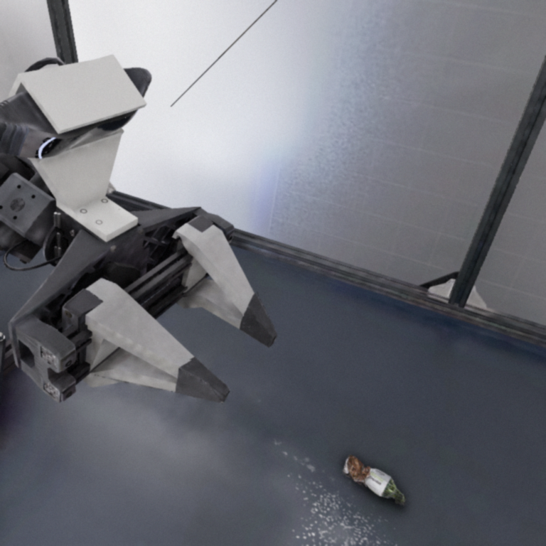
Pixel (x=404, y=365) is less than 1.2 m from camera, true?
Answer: yes
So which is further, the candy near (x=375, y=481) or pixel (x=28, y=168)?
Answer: the candy near (x=375, y=481)
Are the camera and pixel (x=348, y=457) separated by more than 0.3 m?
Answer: yes
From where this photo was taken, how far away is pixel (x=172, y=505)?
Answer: 0.404 m
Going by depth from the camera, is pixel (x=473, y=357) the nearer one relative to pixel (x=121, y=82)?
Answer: no
